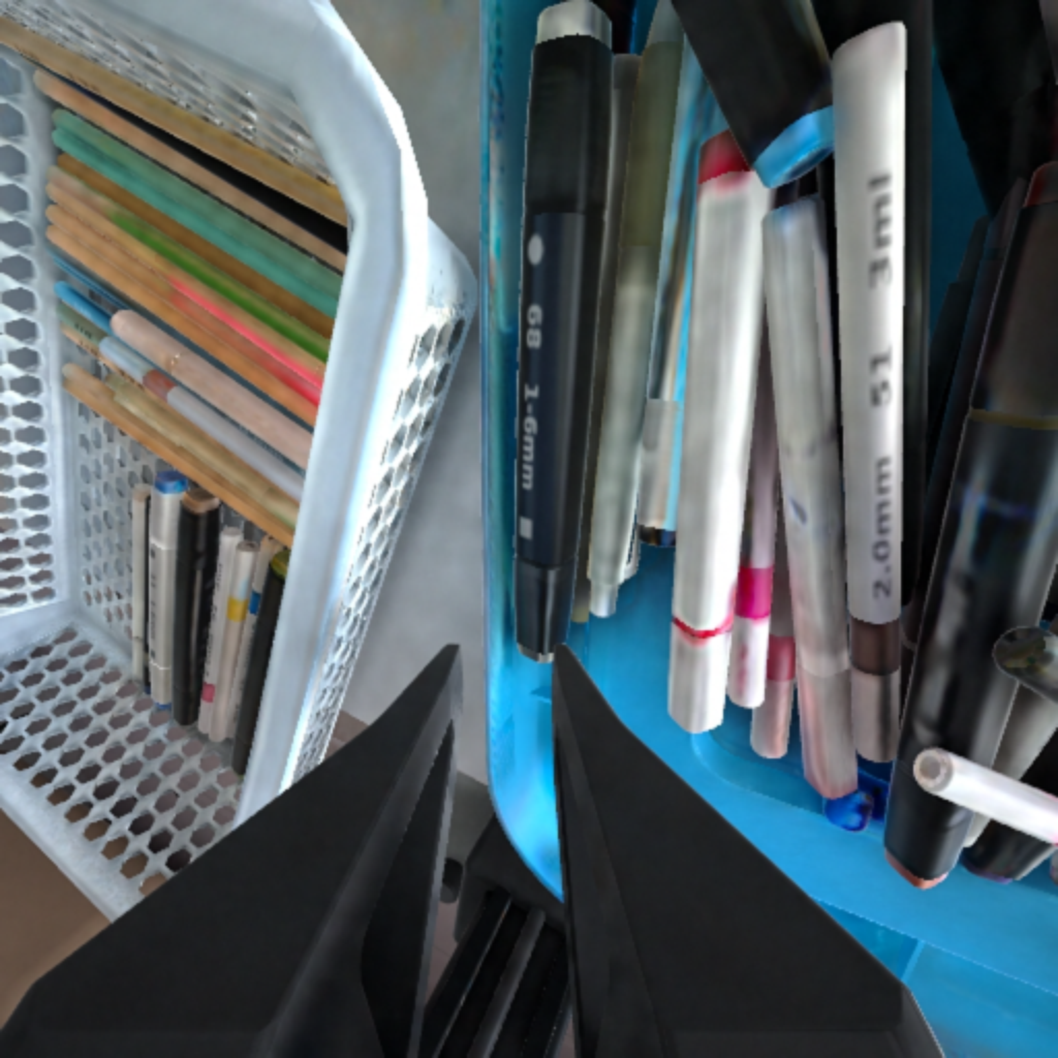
I'm about to grab the thick black marker at (565, 323). How wide is it? -> 19 millimetres.
Not the pixel distance, the real one: how far is the thick black marker at (565, 323) from the white marker at (720, 387)? -> 38 millimetres.
What's your best estimate of how long the thick black marker at (565, 323) is? -> 119 millimetres.
Please tell me the depth of the thick black marker at (565, 323) as seen from the camera. -> 118 millimetres.
